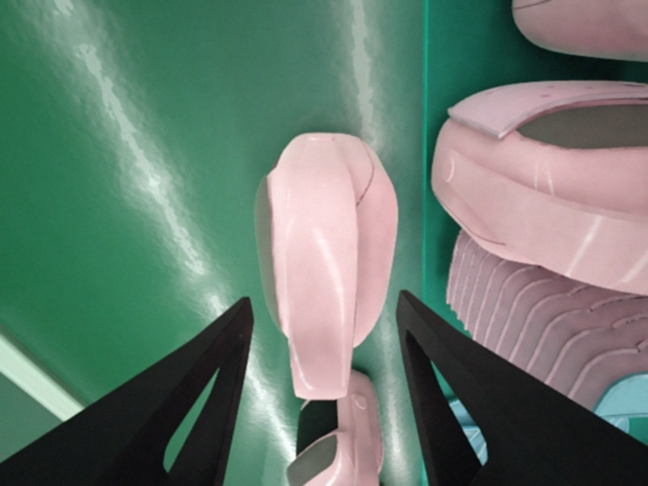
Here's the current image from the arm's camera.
A straight line from the surface at 361,375 to the surface at 551,233 would be 0.25 metres long.
The surface at 361,375 is at a depth of 0.30 metres.
Relative to the camera, the surface at 570,116 sits at a depth of 0.10 metres.
The camera is separated from the surface at 328,66 by 0.16 metres.
Straight-line distance, the surface at 97,209 to the surface at 328,66: 0.19 metres.
Seen from the camera, the surface at 23,216 lies at a depth of 0.21 metres.
From the surface at 23,216 to the surface at 596,441 it is 0.31 metres.
The estimated depth of the surface at 97,209 from the camera is 0.20 metres.
